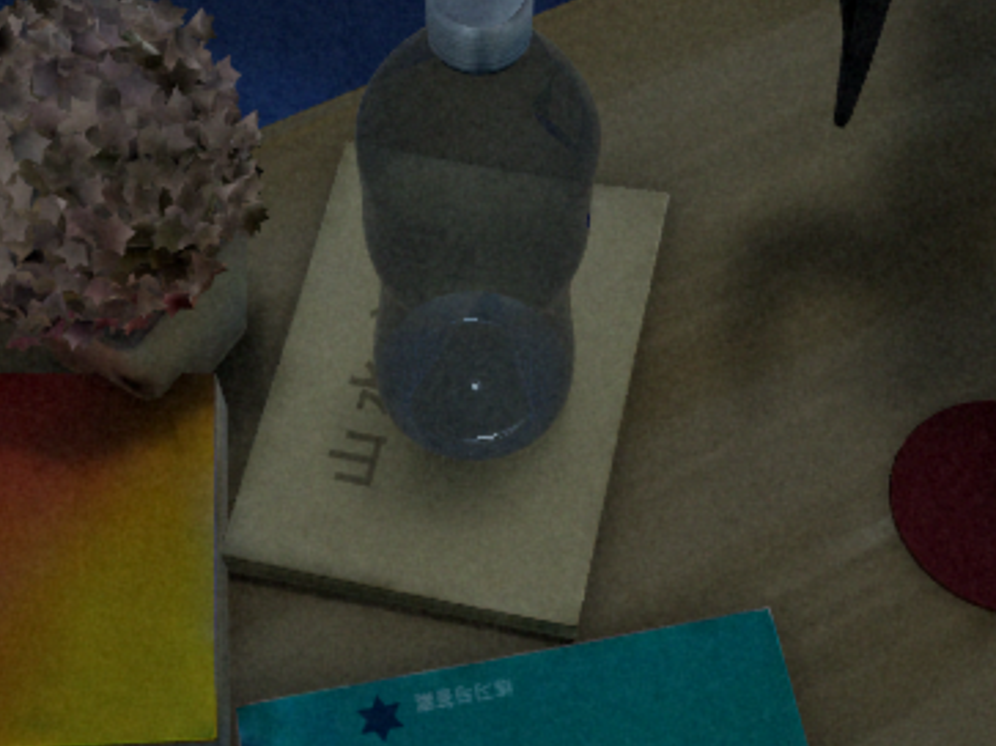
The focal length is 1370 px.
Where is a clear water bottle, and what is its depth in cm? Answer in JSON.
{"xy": [506, 256], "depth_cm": 39.3}
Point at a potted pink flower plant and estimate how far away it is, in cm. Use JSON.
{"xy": [91, 193], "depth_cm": 41.2}
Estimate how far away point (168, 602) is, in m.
0.484
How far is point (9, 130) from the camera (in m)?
0.409
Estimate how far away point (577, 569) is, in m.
0.505
